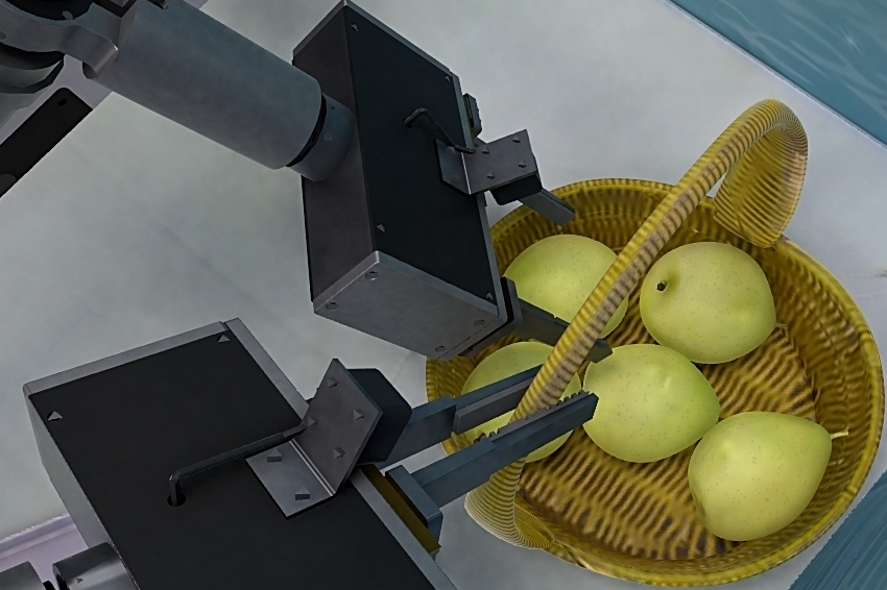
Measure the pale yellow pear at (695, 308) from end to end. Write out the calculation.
Actual span ≈ 7.9 cm
Opposite edges: (648, 332), (764, 274)
Span in the image = √((764 - 648)² + (332 - 274)²) = 130 px
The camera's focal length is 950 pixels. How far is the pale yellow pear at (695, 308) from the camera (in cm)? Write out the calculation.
Depth = focal length × actual span / span in the image = 950 × 7.9 / 130 = 57.7 cm
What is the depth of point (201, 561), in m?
0.280
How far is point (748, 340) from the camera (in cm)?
58.4
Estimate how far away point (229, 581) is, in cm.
27.7
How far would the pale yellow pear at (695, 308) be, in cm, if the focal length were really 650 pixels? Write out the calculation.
Depth = focal length × actual span / span in the image = 650 × 7.9 / 130 = 39.5 cm
